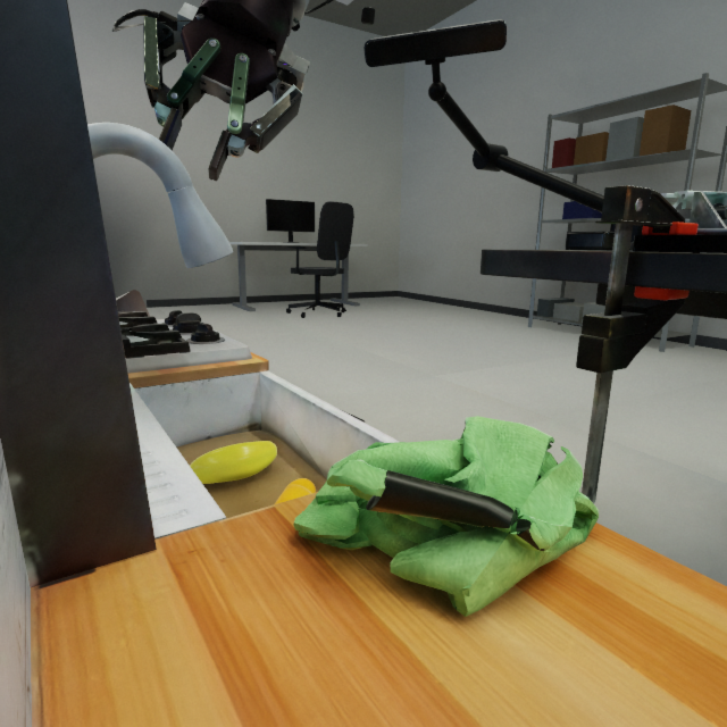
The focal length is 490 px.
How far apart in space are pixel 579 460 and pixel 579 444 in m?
0.153

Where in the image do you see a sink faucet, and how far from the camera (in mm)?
(197, 223), 362 mm

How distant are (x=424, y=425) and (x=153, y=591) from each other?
6.040ft

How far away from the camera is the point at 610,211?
35.0cm

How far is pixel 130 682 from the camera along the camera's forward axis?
0.161 metres

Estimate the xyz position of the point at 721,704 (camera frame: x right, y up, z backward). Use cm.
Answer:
(11.3, -10.8, -15.6)

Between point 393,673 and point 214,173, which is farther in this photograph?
point 214,173

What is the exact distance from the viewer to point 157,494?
0.924 feet

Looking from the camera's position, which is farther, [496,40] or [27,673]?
[496,40]

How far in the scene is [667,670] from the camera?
6.64 inches

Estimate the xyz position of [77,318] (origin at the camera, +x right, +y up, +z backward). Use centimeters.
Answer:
(-11.2, 1.8, -19.4)

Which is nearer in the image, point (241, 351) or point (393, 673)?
point (393, 673)

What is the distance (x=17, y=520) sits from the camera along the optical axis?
19.6 cm

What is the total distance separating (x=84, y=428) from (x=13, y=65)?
133mm

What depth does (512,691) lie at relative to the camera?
160 millimetres

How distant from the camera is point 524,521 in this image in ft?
0.660

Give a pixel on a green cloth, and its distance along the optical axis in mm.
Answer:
(479, 512), 196 mm

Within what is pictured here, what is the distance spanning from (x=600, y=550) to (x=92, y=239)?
0.261 metres

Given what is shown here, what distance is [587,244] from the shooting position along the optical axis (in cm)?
54.1

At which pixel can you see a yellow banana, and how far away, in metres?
(247,456), 0.474 metres
